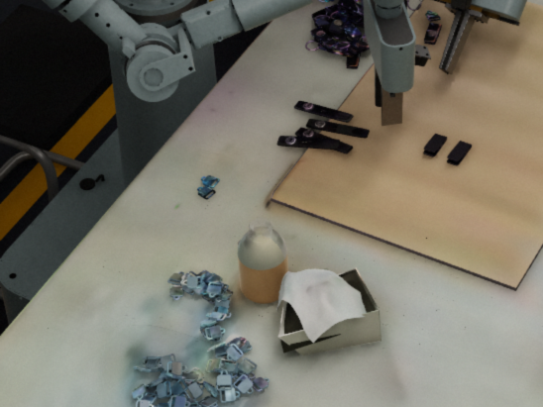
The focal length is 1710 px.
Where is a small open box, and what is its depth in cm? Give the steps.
Position in the image: (335, 318)
Edges: (281, 314), (377, 307)
Apparent size = sqrt((377 - 281)**2 + (314 - 307)**2) = 96 px
Real size ~ 12.5 cm
Depth = focal length * real size / apparent size = 1710 * 12.5 / 96 = 222.7 cm
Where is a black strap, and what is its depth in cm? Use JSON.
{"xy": [334, 112], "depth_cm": 253.7}
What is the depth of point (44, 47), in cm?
315.2
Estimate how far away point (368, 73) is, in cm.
260.4
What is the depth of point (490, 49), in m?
2.64
